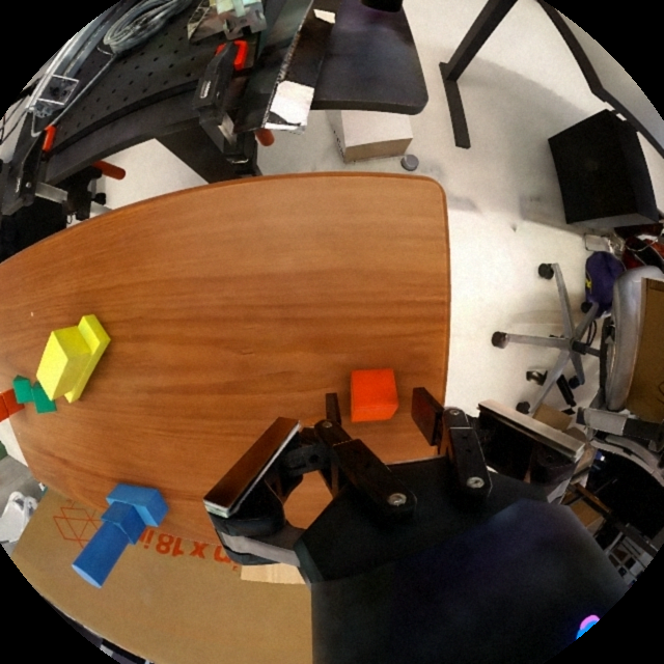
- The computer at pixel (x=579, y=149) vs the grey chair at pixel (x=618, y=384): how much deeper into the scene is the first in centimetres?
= 20.5
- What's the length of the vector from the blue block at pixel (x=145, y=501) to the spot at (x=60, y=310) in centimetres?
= 19.8
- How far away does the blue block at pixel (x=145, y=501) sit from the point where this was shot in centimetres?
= 17.6
